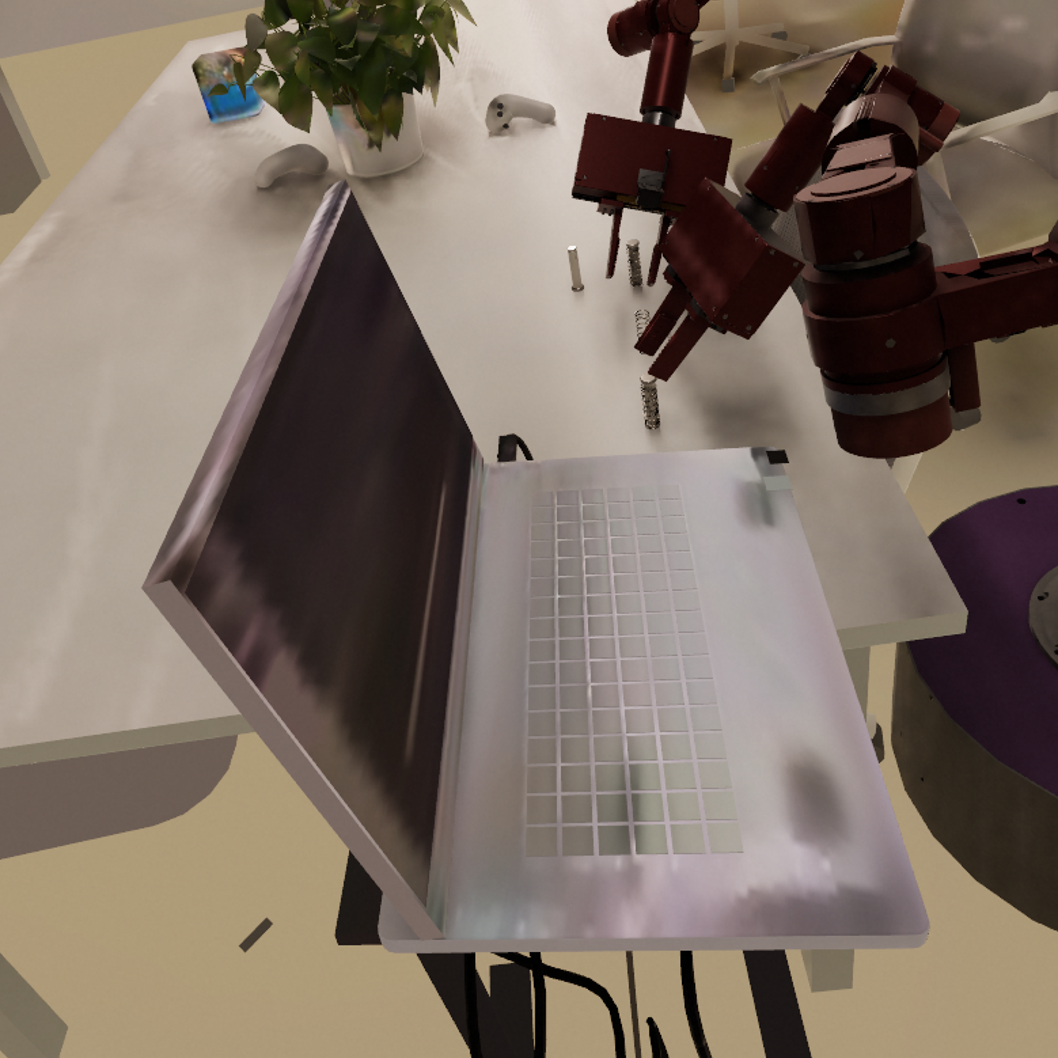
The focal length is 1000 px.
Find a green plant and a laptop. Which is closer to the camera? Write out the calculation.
Green plant: pixel (376, 112), depth: about 157.1 cm
Laptop: pixel (340, 515), depth: about 49.9 cm
Comparison: 49.9 < 157.1
Closer: laptop
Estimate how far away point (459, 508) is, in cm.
68.6
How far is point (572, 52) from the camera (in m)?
2.115
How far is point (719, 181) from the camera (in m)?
1.087
